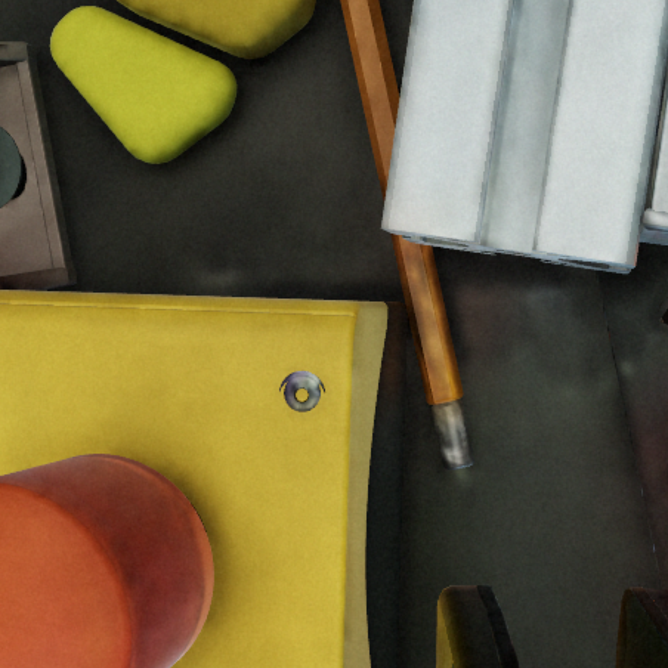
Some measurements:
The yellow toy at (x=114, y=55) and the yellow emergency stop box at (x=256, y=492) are 101 mm apart.
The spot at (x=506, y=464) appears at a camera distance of 235 mm.
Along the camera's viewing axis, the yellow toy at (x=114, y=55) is 239 mm out.
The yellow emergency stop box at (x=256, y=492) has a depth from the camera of 186 mm.
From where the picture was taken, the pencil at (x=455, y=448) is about 231 mm away.
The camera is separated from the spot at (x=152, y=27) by 248 mm.
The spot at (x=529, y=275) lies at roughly 233 mm from the camera.
